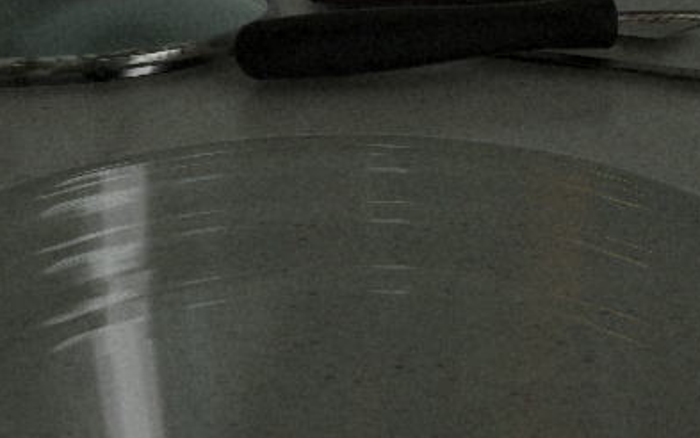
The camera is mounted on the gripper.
Distance (the black handled utensil at pixel (449, 38), the glass pot lid at pixel (120, 27)) (centimetres) = 11.5
depth to the spot at (259, 38) (centimetres) = 39.7
the black handled utensil at pixel (449, 38) depth (centimetres) = 40.9
the glass pot lid at pixel (120, 27) distance from lens (centimetres) = 42.3
the spot at (597, 136) camera range (centimetres) = 34.9
the spot at (487, 54) distance from lens (centimetres) = 41.9
distance from the spot at (428, 125) to the spot at (259, 38) (centimetres) = 7.2
relative depth the spot at (73, 109) wrt the spot at (15, 170) (centimetres) = 5.5
